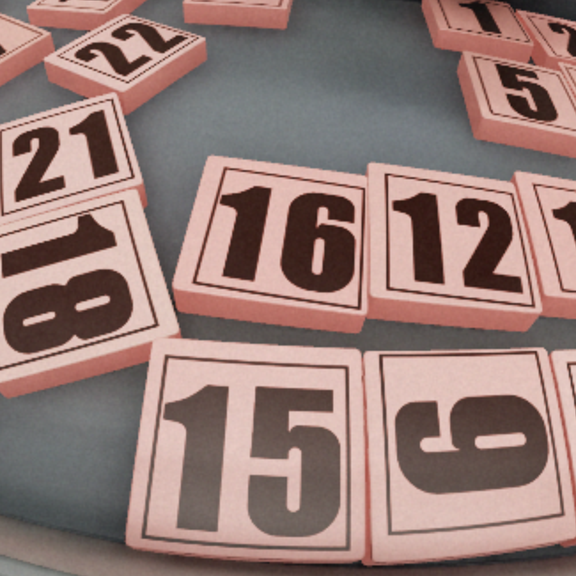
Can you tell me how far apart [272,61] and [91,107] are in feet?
0.16

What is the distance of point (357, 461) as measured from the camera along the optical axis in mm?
70

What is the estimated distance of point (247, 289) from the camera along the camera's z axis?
0.270 ft

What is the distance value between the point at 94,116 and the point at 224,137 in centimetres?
2.8

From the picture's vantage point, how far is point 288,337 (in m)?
0.09

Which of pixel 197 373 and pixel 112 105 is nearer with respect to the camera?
pixel 197 373

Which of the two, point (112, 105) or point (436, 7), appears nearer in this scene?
point (112, 105)

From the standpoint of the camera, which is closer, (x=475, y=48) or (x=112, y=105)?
(x=112, y=105)

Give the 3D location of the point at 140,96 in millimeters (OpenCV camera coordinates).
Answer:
(-33, -43, 115)

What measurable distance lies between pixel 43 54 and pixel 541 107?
0.426 feet

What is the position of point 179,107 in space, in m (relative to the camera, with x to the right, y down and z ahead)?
(-0.024, -0.041, 0.117)

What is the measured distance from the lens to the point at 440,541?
64 millimetres

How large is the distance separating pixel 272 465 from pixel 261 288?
0.03 m

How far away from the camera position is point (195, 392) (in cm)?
7.3

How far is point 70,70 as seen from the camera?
114 millimetres

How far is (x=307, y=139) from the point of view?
0.11 metres

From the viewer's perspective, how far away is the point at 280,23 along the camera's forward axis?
0.459 ft
